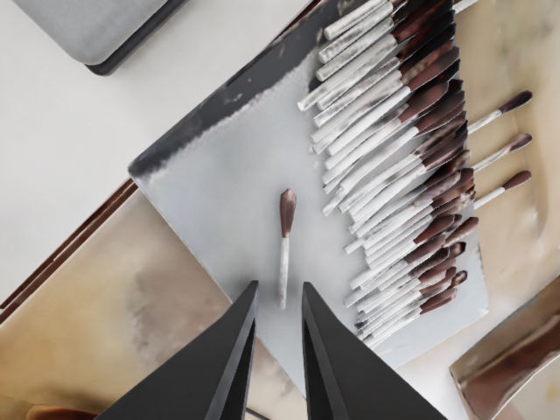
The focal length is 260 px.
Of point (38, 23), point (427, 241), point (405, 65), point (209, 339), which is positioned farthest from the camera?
point (38, 23)

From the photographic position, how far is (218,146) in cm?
8.8

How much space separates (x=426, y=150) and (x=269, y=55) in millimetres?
72

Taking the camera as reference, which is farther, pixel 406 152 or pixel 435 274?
pixel 435 274

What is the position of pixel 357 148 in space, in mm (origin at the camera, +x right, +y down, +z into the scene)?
(30, -24, 99)

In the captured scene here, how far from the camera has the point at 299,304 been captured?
0.12 metres

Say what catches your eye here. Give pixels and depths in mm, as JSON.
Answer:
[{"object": "brown-tipped stick", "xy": [420, 10], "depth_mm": 85}]

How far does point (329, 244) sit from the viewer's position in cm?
11.5

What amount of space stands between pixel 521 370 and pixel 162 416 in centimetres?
26.3

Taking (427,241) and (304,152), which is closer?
(304,152)

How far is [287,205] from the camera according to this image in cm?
9.7

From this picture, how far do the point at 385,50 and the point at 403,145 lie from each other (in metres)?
0.04

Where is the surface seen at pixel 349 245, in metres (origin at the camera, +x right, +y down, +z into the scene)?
(0.031, 0.016, 0.114)

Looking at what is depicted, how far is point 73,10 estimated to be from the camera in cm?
46.6

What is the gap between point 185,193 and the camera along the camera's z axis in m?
0.09

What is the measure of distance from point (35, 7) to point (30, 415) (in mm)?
642

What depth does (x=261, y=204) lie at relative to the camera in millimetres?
100

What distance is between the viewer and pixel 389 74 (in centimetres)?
9.4
